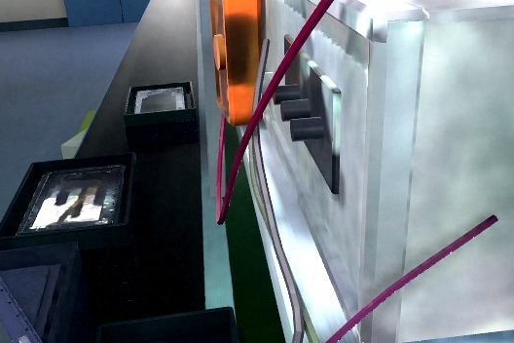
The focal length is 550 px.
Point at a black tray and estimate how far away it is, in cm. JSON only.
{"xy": [140, 117], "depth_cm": 165.1}
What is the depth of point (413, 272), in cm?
24.9
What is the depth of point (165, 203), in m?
1.374
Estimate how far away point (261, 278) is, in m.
1.071
